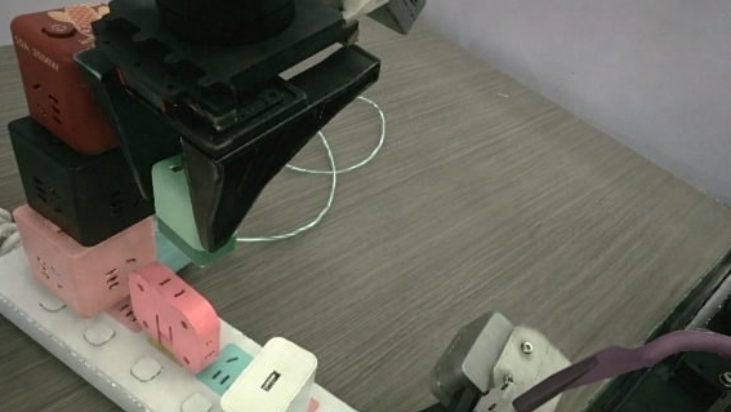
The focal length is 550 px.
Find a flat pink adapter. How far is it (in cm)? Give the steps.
Location: (165, 320)
Edge pixels: (132, 272), (217, 357)
Size in pixels = sqrt((217 - 132)^2 + (357 - 272)^2) = 120 px
True size: about 7.3 cm
Distance from the camera = focal length * true size / size in pixels = 550 * 7.3 / 120 = 33.5 cm
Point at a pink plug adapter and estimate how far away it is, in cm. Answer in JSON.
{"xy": [56, 256], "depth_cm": 33.4}
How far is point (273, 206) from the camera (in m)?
0.531
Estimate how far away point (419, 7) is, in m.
0.295
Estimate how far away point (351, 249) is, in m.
0.509
